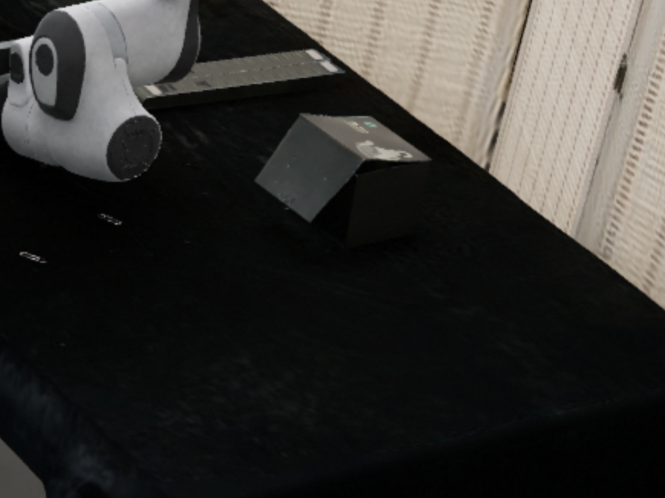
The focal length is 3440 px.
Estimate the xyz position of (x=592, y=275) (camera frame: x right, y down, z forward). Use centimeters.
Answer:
(27.5, 2.8, 364.1)

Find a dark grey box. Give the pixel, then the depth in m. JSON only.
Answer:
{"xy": [350, 156], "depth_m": 3.559}

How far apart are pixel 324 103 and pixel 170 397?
696 mm

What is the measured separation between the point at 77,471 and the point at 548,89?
3.855 feet

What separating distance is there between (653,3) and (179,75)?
570 mm

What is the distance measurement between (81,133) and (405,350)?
394 millimetres

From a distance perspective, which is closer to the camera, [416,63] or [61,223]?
[61,223]

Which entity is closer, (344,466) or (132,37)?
(344,466)

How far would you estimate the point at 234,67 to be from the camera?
3.89m

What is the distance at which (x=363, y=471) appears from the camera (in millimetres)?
3245

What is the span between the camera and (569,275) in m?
3.64

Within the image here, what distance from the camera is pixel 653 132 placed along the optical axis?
382.7 cm

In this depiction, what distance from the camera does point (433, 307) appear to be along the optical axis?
11.585 feet

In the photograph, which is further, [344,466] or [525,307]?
[525,307]

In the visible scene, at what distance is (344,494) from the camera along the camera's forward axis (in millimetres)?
3242

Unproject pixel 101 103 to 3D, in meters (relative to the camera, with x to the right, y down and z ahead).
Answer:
(-0.232, -0.147, 3.462)

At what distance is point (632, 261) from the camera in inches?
153.13

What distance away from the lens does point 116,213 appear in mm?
3584
